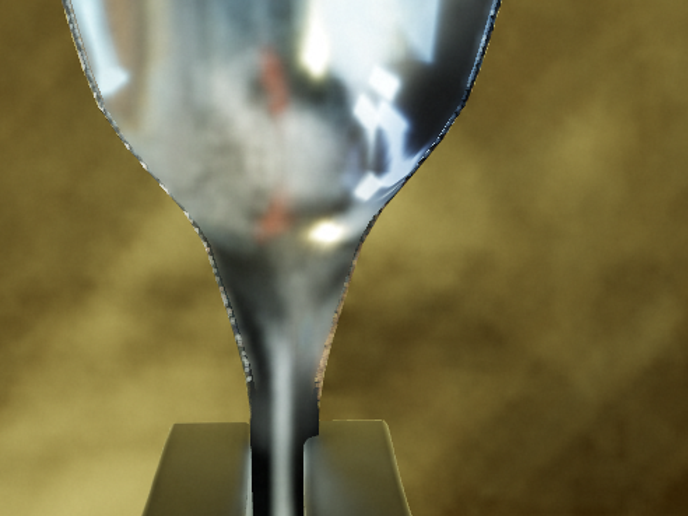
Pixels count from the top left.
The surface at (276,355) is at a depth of 9.4 cm.
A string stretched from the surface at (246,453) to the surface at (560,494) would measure 24.3 cm.
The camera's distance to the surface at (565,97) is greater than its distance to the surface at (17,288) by 3.9 cm.
